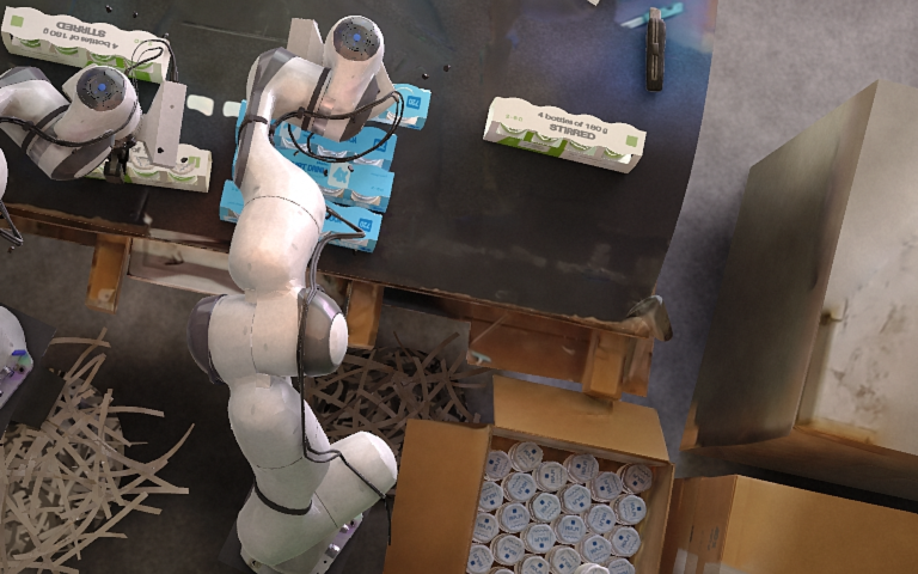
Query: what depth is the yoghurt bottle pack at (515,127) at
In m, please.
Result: 2.58
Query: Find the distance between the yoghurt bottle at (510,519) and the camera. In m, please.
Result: 2.69
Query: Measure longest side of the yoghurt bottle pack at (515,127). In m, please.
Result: 0.28
